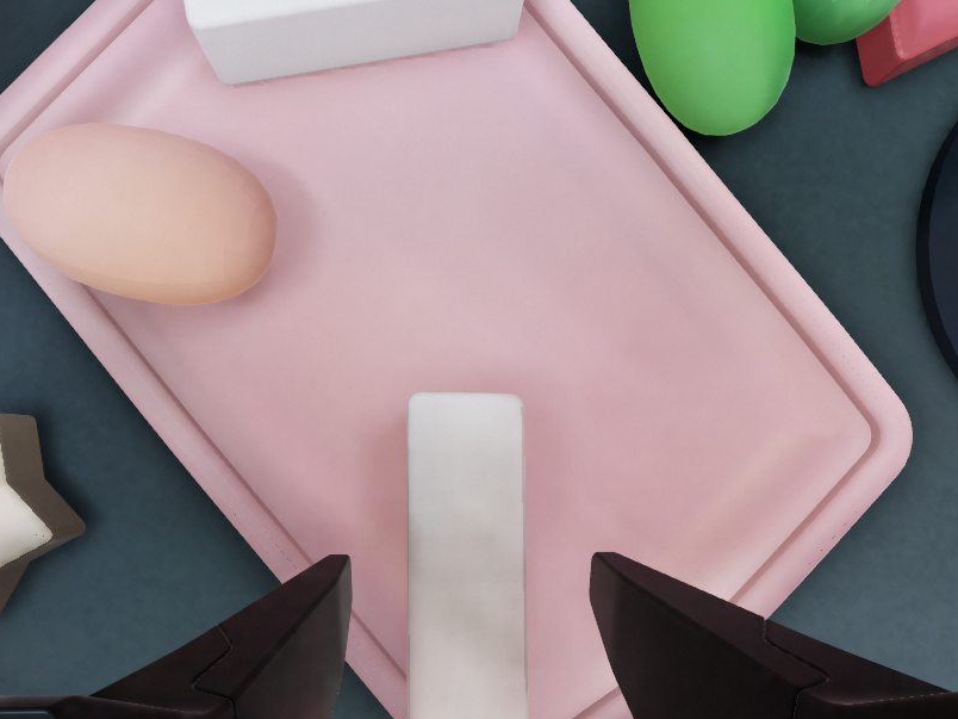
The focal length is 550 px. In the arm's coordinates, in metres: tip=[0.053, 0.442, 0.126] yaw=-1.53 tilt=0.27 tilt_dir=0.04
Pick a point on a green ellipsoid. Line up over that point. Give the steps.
Green ellipsoid: pixel (733, 18)
Where the gripper would land: (459, 548)
Offset right in the picture ≈ 0.062 m
Offset up in the picture ≈ 0.123 m
Picture right, in the arm's axes = (cos(yaw), sin(yaw)) = (cos(-1.53), sin(-1.53)) = (0.041, -0.999)
Picture up, in the arm's axes = (-sin(yaw), cos(yaw)) = (0.999, 0.041)
Move = offset right × picture right + offset up × picture up = 0.062 × (0.041, -0.999) + 0.123 × (0.999, 0.041) = (0.125, -0.057) m
Goal = tip + move = (0.053, 0.442) + (0.125, -0.057) = (0.178, 0.385) m
Length of the move = √(0.125² + (-0.057)²) = 0.137 m
Lined up before the move (within 0.02 m)? 0.137 ≥ 0.02, so no
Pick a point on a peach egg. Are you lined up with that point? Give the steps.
Peach egg: pixel (215, 211)
Where the gripper would land: (459, 548)
Offset right in the picture ≈ -0.051 m
Offset up in the picture ≈ 0.074 m
Picture right, in the arm's axes = (cos(yaw), sin(yaw)) = (cos(-1.53), sin(-1.53)) = (0.041, -0.999)
Picture up, in the arm's axes = (-sin(yaw), cos(yaw)) = (0.999, 0.041)
Move = offset right × picture right + offset up × picture up = -0.051 × (0.041, -0.999) + 0.074 × (0.999, 0.041) = (0.072, 0.054) m
Goal = tip + move = (0.053, 0.442) + (0.072, 0.054) = (0.125, 0.496) m
Length of the move = √(0.072² + 0.054²) = 0.090 m
Lined up (within 0.02 m)? 0.090 ≥ 0.02, so no
